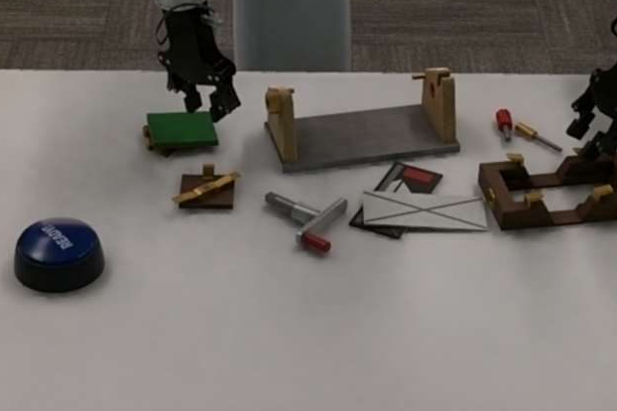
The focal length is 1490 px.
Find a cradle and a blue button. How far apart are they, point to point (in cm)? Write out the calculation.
Cradle: pixel (378, 133), depth ≈ 164.3 cm
Blue button: pixel (64, 259), depth ≈ 141.1 cm
Offset across the image ≈ 33.4 cm
Depth offset = 164.3 - 141.1 = 23.2 cm
Distance = √(offset across the image² + depth offset²) = √(33.4² + 23.2²) = 40.7 cm
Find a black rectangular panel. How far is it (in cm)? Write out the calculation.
Pixel: (404, 174)
Edge pixels: (384, 176), (440, 180)
Size in pixels = √((440 - 384)² + (180 - 176)²) = 56 px
True size ≈ 6.0 cm
Depth = focal length × true size / size in pixels = 1490 × 6.0 / 56 = 159.6 cm
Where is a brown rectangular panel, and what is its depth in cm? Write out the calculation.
Pixel: (196, 188)
Edge pixels: (180, 185), (234, 188)
Size in pixels = √((234 - 180)² + (188 - 185)²) = 54 px
True size ≈ 5.7 cm
Depth = focal length × true size / size in pixels = 1490 × 5.7 / 54 = 157.3 cm
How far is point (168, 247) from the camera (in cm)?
148.4
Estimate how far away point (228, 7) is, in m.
3.477
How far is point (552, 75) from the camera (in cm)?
177.3
